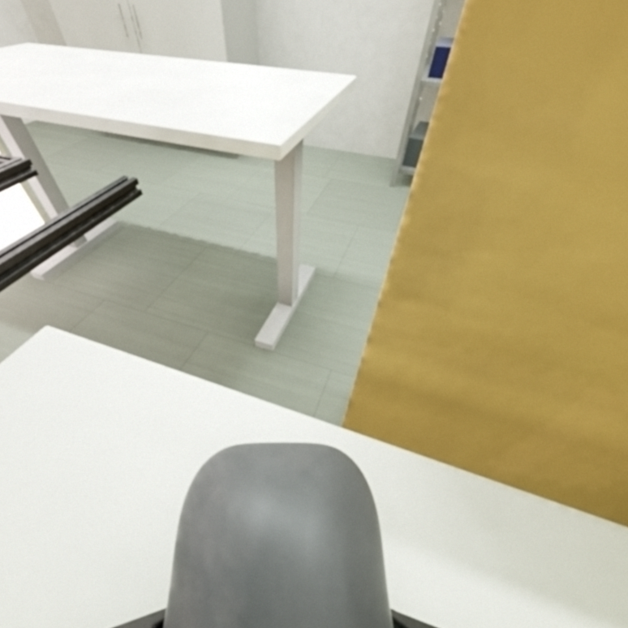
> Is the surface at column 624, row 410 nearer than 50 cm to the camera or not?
yes
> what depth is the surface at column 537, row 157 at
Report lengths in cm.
15.5 cm, roughly.
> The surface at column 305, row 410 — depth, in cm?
100.2 cm, roughly.
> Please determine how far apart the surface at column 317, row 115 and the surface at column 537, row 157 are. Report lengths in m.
Somewhere around 0.766 m.
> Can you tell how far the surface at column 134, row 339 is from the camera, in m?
It's roughly 1.165 m from the lens.
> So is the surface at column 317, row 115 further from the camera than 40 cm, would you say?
yes
